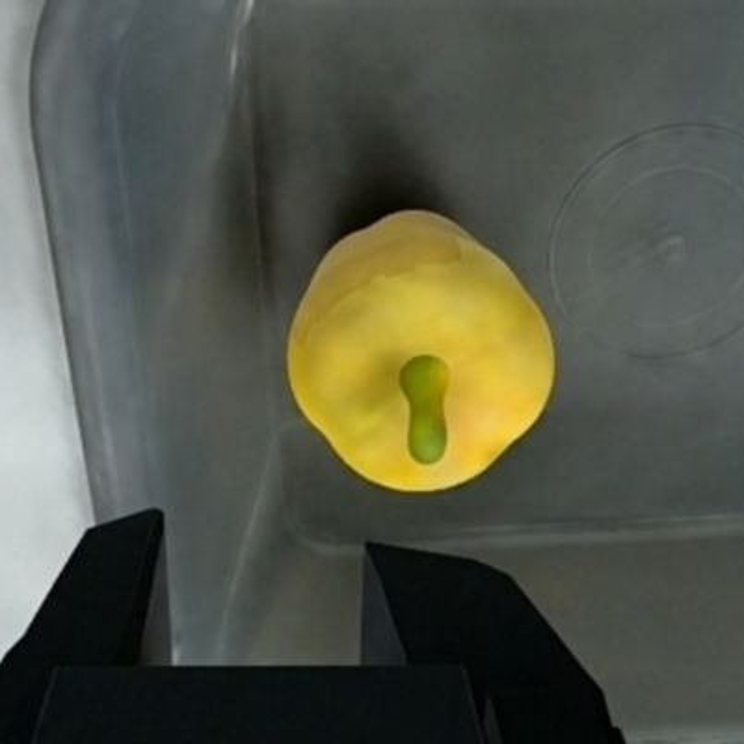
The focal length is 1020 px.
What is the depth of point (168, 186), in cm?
18.3
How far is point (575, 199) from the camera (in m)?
0.231
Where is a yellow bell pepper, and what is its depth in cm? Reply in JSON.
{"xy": [438, 352], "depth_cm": 18.9}
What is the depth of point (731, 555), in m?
0.255
